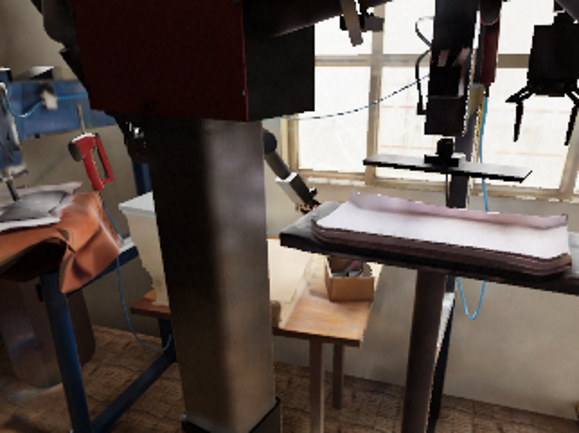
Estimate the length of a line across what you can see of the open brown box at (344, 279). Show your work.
True size: about 16.4 cm
Endpoints: (324, 279), (375, 279)
Apparent size = 375 - 324 = 51 px
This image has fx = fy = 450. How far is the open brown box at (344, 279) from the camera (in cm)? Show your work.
Distance from the camera = focal length * true size / apparent size = 450 * 16.4 / 51 = 144.7 cm
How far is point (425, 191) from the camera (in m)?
1.795
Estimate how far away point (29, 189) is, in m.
1.636
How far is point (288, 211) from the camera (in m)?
2.013
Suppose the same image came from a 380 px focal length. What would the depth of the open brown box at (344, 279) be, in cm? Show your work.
Distance from the camera = focal length * true size / apparent size = 380 * 16.4 / 51 = 122.2 cm
